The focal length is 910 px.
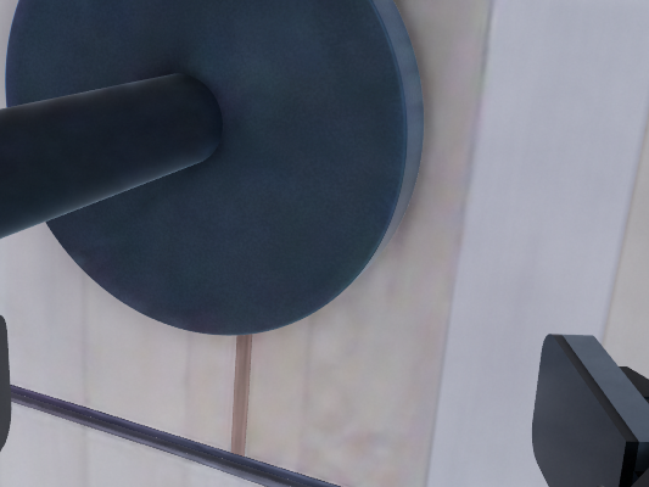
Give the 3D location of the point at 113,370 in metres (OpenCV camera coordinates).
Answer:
(-0.178, 0.107, 0.769)

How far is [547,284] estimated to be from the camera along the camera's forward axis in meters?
0.603

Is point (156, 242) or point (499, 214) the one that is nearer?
point (499, 214)

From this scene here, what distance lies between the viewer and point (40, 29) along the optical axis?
0.645 m

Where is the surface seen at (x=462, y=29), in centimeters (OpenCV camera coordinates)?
(8.7, -13.5, 57.7)

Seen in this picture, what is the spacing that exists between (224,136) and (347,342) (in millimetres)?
179

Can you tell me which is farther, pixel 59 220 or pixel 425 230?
pixel 59 220

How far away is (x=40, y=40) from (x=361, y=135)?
24.9cm

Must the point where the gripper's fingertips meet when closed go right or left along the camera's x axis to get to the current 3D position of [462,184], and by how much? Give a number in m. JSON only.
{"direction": "right", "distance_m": 0.099}

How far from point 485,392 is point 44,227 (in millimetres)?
381

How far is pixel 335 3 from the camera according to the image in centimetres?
55.7

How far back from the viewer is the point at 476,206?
607 millimetres

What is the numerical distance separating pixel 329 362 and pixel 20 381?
30.7cm

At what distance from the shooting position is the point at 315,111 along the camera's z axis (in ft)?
1.906

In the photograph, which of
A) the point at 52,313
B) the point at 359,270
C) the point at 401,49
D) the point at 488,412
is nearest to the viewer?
the point at 401,49

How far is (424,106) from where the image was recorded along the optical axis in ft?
1.971

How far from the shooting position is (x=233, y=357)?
28.24 inches

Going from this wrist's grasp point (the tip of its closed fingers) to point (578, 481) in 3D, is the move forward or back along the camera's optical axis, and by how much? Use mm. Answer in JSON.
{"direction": "back", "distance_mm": 26}

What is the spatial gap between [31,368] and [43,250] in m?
0.116

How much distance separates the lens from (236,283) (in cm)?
64.3

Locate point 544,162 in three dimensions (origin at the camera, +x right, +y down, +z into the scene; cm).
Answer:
(14.0, -5.1, 58.1)

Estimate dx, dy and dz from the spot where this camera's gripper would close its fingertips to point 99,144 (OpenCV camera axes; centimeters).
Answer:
(-11.2, -7.3, 33.2)

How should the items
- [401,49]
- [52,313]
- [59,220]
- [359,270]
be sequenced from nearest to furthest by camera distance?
[401,49] < [359,270] < [59,220] < [52,313]

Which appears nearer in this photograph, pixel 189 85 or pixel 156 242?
pixel 189 85

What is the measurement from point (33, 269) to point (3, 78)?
6.33 inches

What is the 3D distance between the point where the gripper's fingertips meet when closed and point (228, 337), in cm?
56.7

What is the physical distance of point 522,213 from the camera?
0.596 metres
